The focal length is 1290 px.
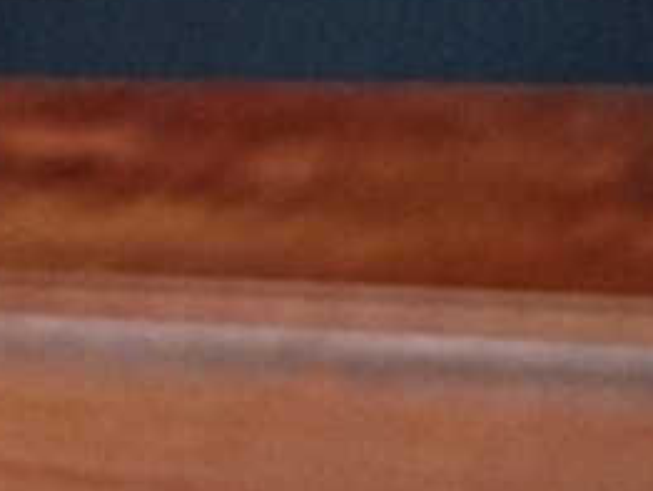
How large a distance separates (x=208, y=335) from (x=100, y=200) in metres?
0.018

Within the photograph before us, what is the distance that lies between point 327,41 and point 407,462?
0.785 m

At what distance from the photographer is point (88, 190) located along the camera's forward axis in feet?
0.361

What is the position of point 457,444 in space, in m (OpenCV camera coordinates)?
(0.010, 0.016, 0.103)

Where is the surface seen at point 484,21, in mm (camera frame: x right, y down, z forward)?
(102, -146, 878)

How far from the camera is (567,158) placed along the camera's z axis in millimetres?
110

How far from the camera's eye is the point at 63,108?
4.70 inches

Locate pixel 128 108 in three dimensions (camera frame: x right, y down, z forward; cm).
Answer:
(-1.8, -1.3, 11.9)

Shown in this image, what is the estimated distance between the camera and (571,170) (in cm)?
10.9

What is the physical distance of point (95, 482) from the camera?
11.2 centimetres

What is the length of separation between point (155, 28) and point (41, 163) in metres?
0.809

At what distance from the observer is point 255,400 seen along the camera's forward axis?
0.102 meters

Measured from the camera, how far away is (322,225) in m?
0.105

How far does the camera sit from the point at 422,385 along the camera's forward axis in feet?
0.325

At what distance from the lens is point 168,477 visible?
0.110 meters
